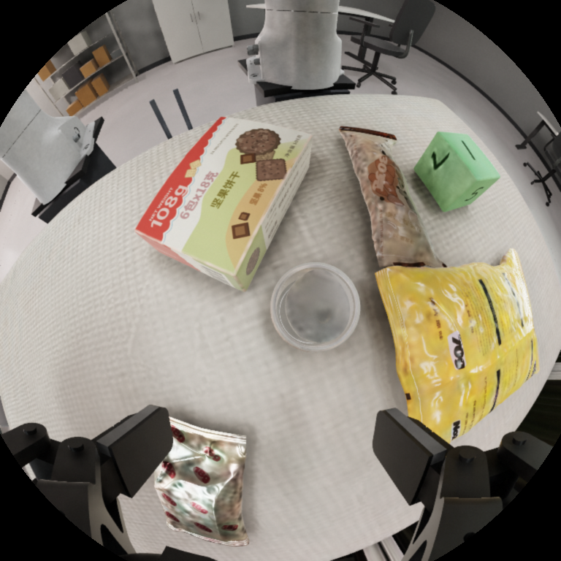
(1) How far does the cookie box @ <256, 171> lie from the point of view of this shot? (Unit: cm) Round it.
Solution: I'd estimate 16 cm.
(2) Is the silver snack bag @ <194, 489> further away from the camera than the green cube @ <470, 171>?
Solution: Nope
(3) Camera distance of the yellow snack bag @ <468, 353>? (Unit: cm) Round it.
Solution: About 12 cm from the camera.
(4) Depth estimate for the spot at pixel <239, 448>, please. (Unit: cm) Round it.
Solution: I'd estimate 14 cm.
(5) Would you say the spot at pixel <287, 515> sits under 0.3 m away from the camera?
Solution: Yep
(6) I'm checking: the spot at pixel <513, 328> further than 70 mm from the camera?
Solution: Yep
